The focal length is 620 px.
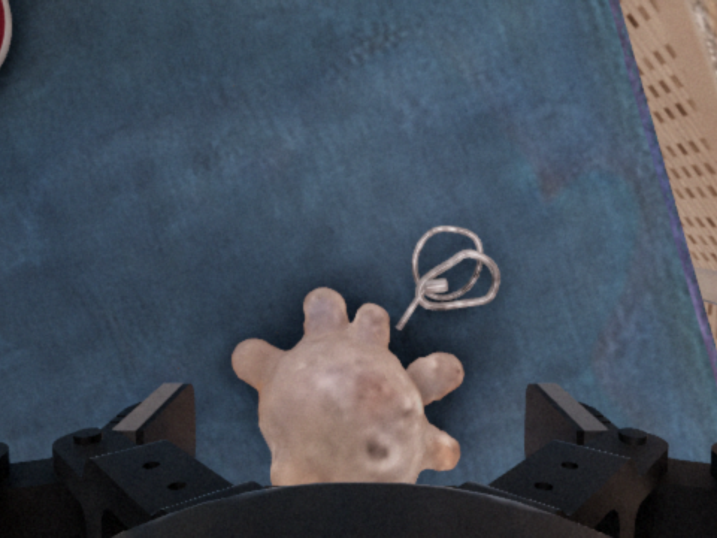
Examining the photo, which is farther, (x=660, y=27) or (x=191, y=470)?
(x=660, y=27)

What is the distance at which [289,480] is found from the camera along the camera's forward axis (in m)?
0.199

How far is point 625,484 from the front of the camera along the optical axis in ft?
0.303

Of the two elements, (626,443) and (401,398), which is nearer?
(626,443)

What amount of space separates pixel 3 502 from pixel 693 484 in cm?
11.9

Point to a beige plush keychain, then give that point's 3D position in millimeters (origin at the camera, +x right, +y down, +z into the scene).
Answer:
(315, 432), at (-14, 52, 198)

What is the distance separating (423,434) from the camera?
211 mm

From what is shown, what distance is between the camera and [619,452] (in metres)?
0.109

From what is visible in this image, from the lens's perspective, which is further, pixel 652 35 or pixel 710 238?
pixel 710 238

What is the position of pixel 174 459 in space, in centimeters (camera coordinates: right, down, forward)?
(-2.8, 2.9, 9.3)

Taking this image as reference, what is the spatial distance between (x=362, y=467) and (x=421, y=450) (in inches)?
0.98

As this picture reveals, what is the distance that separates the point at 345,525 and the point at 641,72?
19.69 inches

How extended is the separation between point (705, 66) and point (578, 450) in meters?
0.381

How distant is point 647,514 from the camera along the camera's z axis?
0.109 m

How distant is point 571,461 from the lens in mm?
93

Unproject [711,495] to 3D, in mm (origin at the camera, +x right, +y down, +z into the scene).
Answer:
(60, 39, 106)

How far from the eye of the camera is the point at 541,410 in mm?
146

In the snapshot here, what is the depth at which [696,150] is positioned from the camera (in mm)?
464
